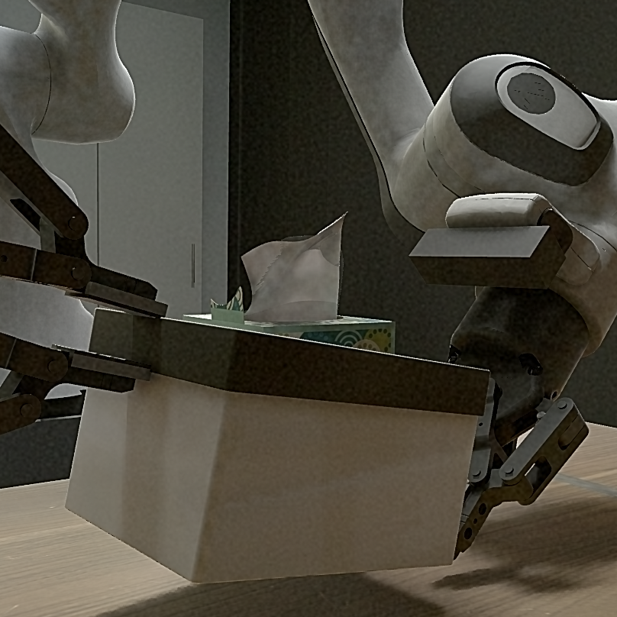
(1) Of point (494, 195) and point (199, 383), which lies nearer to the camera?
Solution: point (199, 383)
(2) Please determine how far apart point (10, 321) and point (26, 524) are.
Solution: 378 millimeters
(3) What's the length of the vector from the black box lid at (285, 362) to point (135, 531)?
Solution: 95 millimeters
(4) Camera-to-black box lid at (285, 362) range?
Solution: 314 millimeters
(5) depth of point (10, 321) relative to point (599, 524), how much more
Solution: 313 millimeters
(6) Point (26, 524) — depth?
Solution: 512 millimeters
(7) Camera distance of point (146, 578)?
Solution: 429 millimeters
